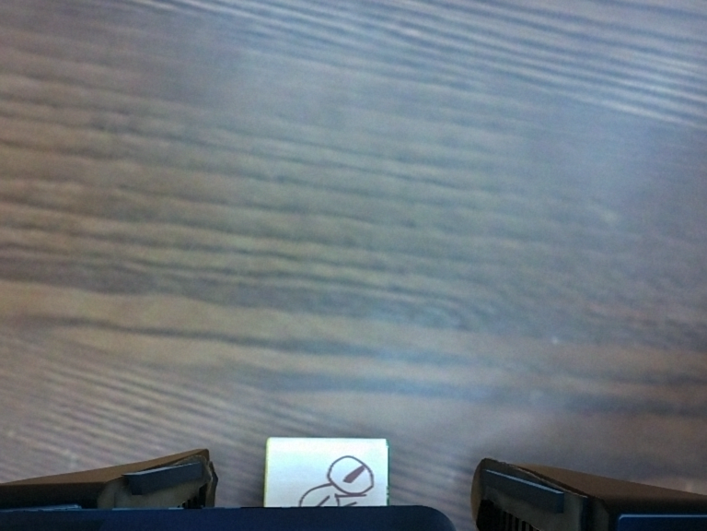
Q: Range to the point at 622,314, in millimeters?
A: Around 211 mm.
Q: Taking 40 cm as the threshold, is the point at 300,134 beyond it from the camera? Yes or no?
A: No
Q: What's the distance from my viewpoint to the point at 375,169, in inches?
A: Maybe 8.8 in.
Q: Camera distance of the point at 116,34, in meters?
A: It's 0.236 m away.
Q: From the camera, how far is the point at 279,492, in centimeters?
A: Estimated at 16.6 cm.
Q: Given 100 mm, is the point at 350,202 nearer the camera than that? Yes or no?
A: No
